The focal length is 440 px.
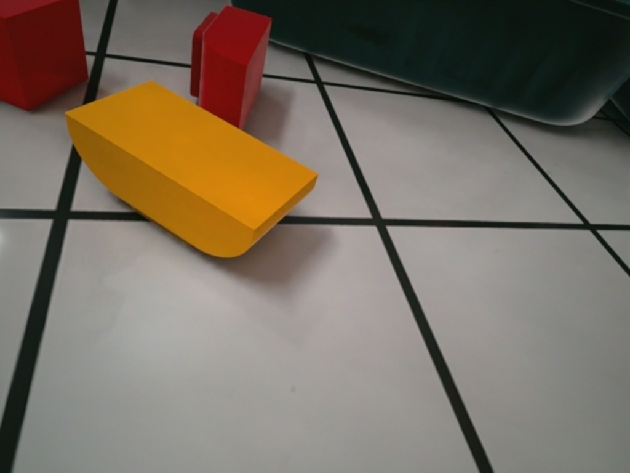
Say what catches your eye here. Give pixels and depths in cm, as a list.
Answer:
- orange toy brick [140,151]: 11.5 cm
- red toy brick [237,60]: 14.7 cm

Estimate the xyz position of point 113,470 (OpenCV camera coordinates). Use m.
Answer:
(-0.039, 0.045, 0.085)

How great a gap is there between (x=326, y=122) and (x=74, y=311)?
5.14 inches

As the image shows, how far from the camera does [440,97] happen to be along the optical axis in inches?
9.67

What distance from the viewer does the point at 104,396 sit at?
0.09 meters

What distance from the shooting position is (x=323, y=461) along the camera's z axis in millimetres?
96

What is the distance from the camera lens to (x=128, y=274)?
0.12 metres

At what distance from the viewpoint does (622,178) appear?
22.9cm

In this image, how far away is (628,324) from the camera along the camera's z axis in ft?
0.49

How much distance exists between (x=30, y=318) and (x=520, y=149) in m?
0.22

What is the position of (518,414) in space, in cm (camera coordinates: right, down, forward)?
(5.4, 4.7, 11.6)

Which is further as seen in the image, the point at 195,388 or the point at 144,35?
the point at 144,35

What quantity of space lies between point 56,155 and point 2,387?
0.08 m

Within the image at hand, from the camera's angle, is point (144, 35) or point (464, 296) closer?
point (464, 296)

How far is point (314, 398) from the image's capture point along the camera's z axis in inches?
4.15

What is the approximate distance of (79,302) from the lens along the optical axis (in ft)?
0.35

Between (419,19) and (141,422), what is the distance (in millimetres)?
203

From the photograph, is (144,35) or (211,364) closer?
(211,364)
